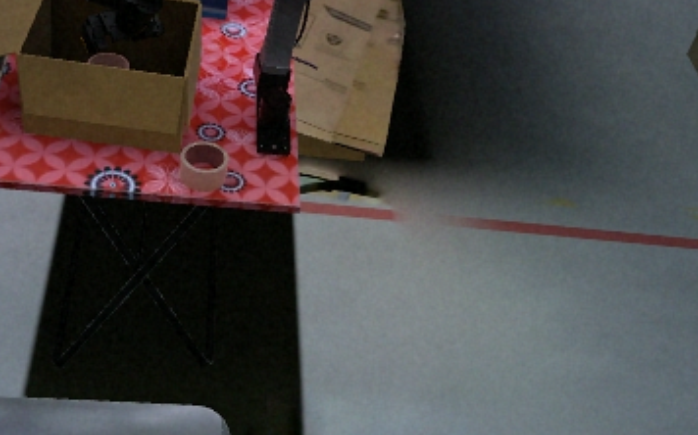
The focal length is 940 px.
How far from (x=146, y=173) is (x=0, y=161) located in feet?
0.871

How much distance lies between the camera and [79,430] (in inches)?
38.17

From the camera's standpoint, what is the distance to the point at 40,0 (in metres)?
1.801

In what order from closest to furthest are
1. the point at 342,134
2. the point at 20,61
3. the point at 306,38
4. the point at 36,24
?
the point at 20,61, the point at 36,24, the point at 342,134, the point at 306,38

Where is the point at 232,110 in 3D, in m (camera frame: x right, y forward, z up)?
(-0.246, 1.980, 0.225)

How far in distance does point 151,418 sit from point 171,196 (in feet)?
2.680

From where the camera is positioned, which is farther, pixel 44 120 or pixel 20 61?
pixel 44 120

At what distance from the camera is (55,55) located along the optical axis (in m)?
1.966

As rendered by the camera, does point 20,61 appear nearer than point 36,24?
Yes

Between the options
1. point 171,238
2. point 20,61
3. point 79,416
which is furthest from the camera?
point 171,238

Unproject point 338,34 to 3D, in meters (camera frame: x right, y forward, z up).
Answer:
(-0.038, 3.254, 0.633)

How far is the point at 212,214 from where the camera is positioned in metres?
2.805

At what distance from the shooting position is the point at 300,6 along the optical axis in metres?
1.742

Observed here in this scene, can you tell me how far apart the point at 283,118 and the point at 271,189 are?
0.174m

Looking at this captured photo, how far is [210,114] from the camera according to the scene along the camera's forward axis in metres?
1.957

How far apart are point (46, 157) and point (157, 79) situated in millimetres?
273

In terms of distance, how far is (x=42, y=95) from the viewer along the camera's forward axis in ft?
5.671

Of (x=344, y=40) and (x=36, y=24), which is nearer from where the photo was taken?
(x=36, y=24)

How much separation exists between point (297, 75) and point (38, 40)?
1286 millimetres

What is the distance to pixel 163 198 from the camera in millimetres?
1765

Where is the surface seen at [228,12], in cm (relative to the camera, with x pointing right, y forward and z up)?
(-28.9, 224.8, 49.0)

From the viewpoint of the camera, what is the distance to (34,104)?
1.745 m

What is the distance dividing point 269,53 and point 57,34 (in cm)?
47.2
